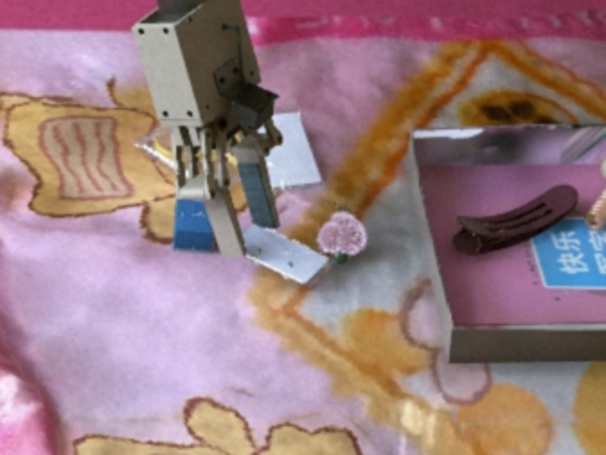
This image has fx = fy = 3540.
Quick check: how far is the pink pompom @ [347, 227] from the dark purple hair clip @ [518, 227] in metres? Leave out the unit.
0.14

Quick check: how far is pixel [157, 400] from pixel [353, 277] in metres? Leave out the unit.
0.21

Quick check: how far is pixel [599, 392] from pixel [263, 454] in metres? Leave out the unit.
0.26

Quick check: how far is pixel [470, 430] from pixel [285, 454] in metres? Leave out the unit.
0.14

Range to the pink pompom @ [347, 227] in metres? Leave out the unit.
2.67

